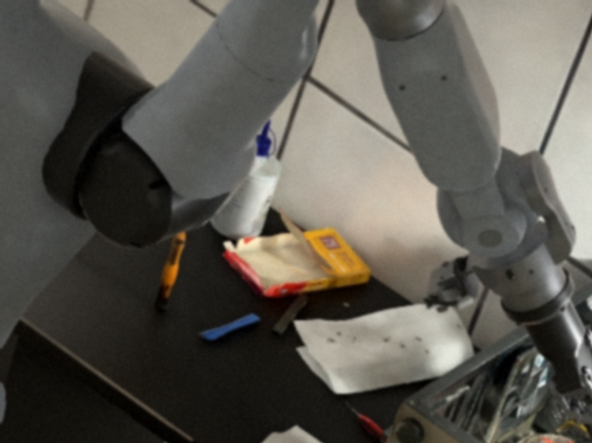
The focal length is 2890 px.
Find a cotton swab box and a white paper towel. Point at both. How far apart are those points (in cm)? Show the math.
Cotton swab box: pixel (313, 255), depth ≈ 320.3 cm
White paper towel: pixel (379, 345), depth ≈ 315.4 cm
Offset across the image ≈ 12.6 cm
Depth offset = 320.3 − 315.4 = 4.9 cm
Distance = √(offset across the image² + depth offset²) = √(12.6² + 4.9²) = 13.5 cm
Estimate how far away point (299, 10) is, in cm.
236.9
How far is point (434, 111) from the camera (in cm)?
245.1
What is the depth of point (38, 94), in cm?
249.1
